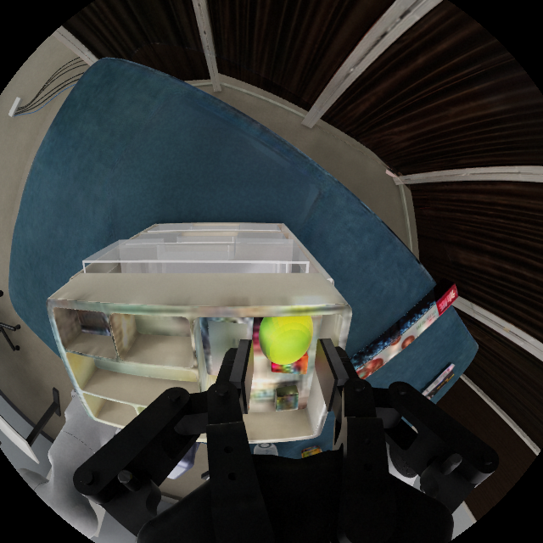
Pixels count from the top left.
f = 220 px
From where this photo was taken, how far away is the point at (452, 414)? Use a full sentence. -> The z-distance from the camera to the point at (452, 414) is 829 millimetres.
Work out how far the point at (428, 353) is from the point at (413, 411). Use a full sentence. -> The actual distance between the point at (428, 353) and the point at (413, 411) is close to 571 millimetres.
Check whether the point at (478, 281) lies at a greater depth than the point at (312, 53). -> yes
Could you estimate how far the point at (413, 411) is from the camera? Use a full sentence. -> The camera sees the point at (413, 411) at a depth of 59 millimetres.
